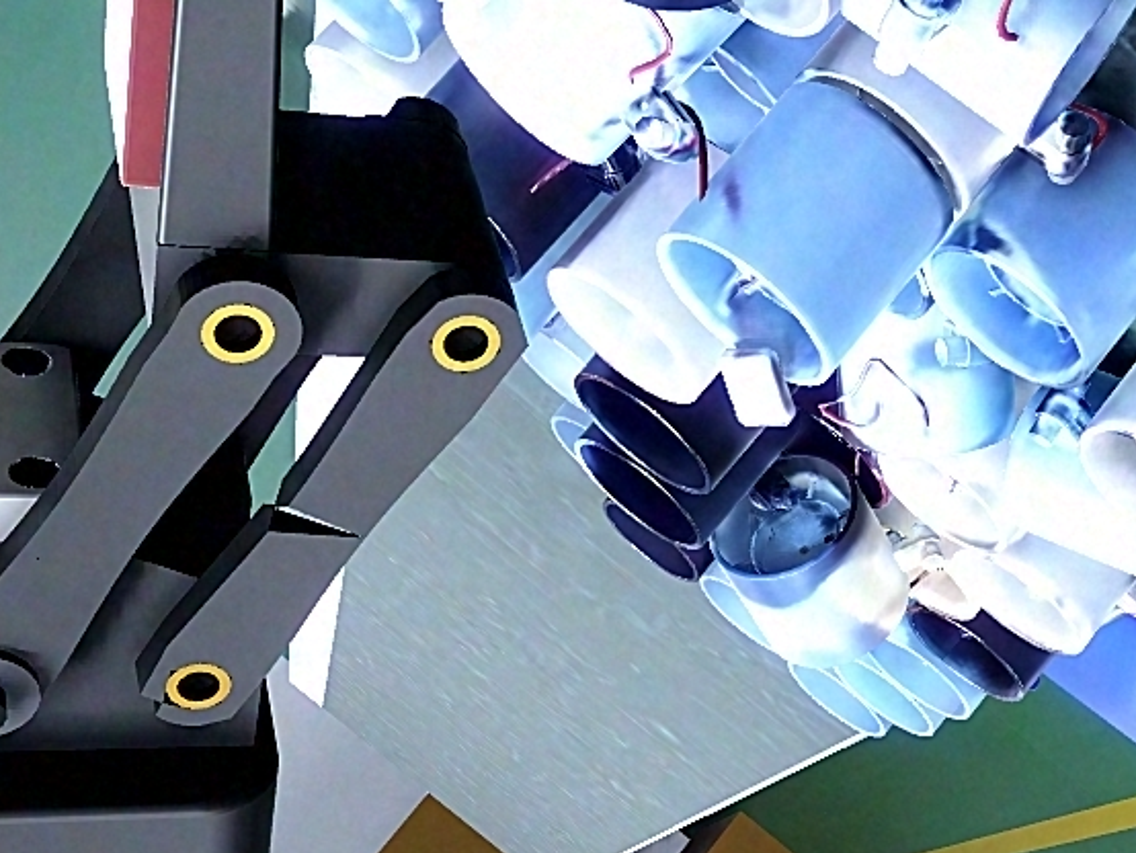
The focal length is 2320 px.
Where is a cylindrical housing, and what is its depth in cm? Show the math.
Position in the image: (829, 548)
Edges: (761, 631), (869, 503)
Size in pixels = √((869 − 761)² + (631 − 503)²) = 167 px
Physical size ≈ 6.2 cm
Depth = focal length × physical size / size in pixels = 2320 × 6.2 / 167 = 86.1 cm
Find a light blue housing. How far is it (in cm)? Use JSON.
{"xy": [796, 212], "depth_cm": 57.9}
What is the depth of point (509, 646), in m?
1.776
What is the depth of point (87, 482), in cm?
20.3
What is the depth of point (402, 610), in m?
1.940
